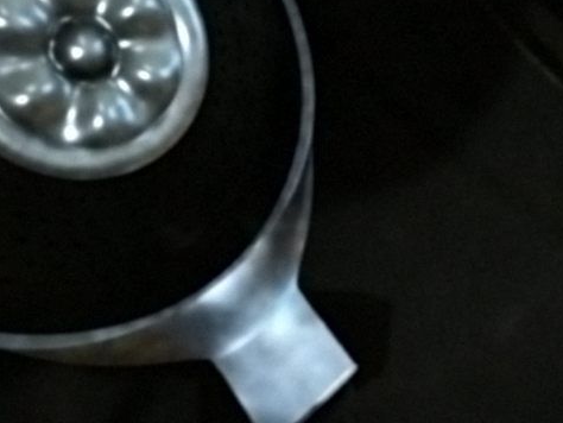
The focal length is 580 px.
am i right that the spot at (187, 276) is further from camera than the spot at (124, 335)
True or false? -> True.
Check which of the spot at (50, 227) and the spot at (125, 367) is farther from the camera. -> The spot at (125, 367).
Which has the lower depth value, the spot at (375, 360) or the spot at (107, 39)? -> The spot at (107, 39).
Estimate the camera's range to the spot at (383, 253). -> 18.0 cm.
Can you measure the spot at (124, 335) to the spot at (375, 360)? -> 10.5 cm.
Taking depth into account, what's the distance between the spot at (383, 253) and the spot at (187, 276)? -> 6.9 cm.
